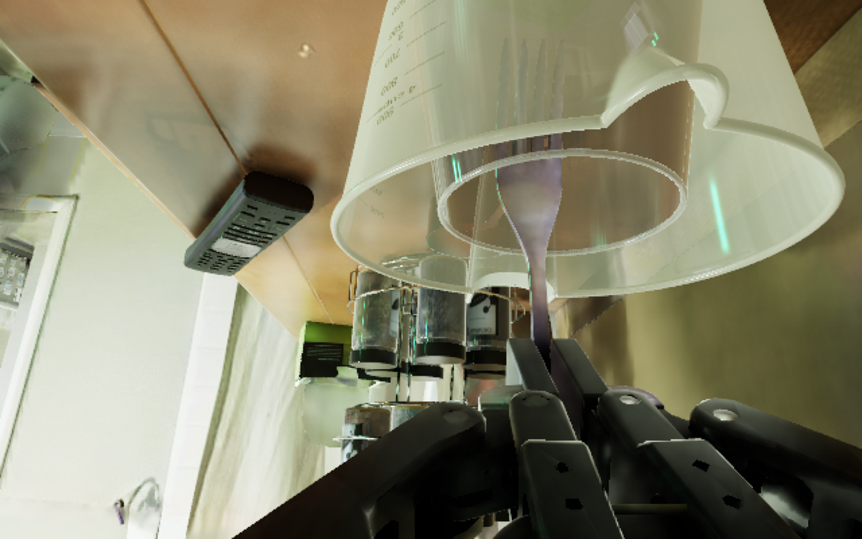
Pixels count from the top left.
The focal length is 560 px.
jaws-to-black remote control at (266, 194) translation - left 0.147 metres / up 0.024 metres / forward 0.229 metres
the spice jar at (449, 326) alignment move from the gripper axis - left 0.018 metres / down 0.096 metres
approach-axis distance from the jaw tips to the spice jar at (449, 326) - 0.291 metres
